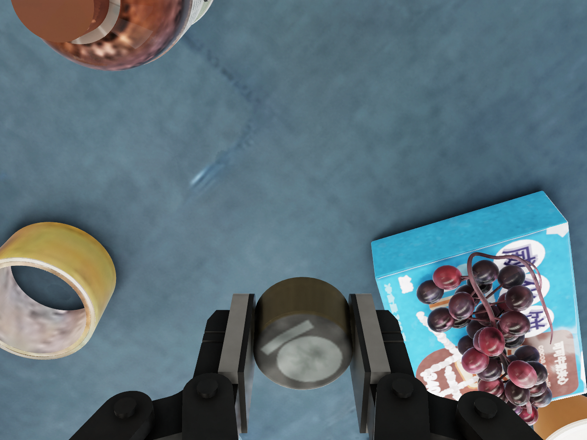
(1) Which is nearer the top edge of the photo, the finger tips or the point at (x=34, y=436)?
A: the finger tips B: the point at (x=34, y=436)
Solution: A: the finger tips
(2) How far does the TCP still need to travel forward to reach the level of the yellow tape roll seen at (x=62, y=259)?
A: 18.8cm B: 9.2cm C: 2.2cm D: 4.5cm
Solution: A: 18.8cm
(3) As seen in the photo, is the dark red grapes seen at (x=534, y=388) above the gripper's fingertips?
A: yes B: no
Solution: B: no
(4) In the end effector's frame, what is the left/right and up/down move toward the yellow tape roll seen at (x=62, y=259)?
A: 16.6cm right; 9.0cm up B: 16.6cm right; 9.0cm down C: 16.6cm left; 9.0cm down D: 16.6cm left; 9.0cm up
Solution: C: 16.6cm left; 9.0cm down
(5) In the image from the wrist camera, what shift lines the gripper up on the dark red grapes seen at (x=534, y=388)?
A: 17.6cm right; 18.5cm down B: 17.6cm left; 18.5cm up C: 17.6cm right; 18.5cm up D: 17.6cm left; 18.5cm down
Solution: A: 17.6cm right; 18.5cm down
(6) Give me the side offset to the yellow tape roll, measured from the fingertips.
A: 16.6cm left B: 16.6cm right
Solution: A: 16.6cm left
